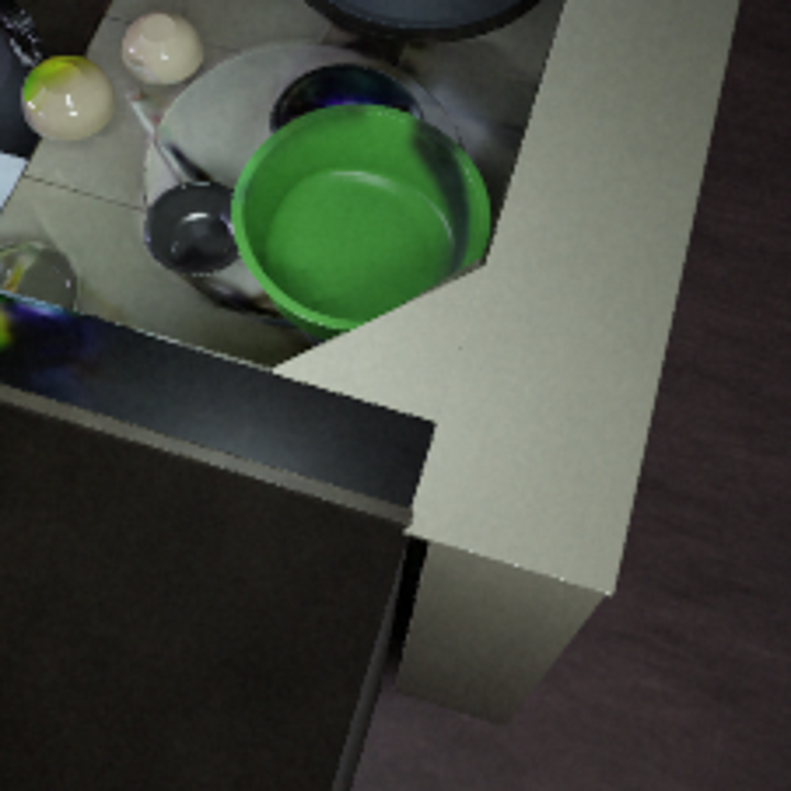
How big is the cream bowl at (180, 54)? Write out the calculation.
Physical size ≈ 13.4 cm
Edges: (122, 47), (203, 47)
Size in pixels = 203 − 122 = 81 px
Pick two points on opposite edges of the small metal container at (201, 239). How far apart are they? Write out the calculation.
Physical size ≈ 14.9 cm
Edges: (192, 182), (192, 276)
Size in pixels = 276 − 182 = 94 px
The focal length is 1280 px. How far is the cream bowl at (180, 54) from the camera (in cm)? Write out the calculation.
Depth = focal length × physical size / size in pixels = 1280 × 13.4 / 81 = 211.8 cm
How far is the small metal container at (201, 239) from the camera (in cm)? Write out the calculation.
Depth = focal length × physical size / size in pixels = 1280 × 14.9 / 94 = 202.9 cm
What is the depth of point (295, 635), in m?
1.43
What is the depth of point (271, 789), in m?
1.35
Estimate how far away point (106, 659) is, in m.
1.41
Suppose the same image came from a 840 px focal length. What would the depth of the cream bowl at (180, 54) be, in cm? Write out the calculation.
Depth = focal length × physical size / size in pixels = 840 × 13.4 / 81 = 139.0 cm
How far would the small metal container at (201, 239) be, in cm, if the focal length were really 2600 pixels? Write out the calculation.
Depth = focal length × physical size / size in pixels = 2600 × 14.9 / 94 = 412.1 cm
